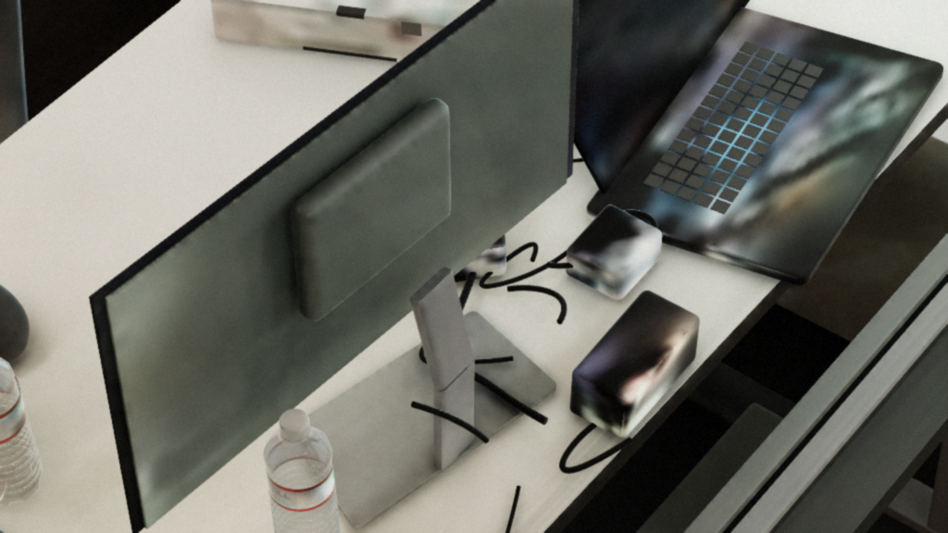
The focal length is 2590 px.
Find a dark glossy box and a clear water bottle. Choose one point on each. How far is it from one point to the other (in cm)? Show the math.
Dark glossy box: at (621, 377), depth: about 241.3 cm
Clear water bottle: at (298, 472), depth: about 223.1 cm
Difference in the image plane: about 29.8 cm
Depth difference = 241.3 - 223.1 = 18.2 cm
Distance = sqrt(difference in the image plane^2 + depth difference^2) = sqrt(29.8^2 + 18.2^2) = 34.9 cm
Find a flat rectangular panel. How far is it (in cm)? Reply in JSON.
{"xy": [240, 302], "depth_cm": 217.2}
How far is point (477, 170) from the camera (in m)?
2.367
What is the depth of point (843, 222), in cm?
261.4
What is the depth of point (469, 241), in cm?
242.9
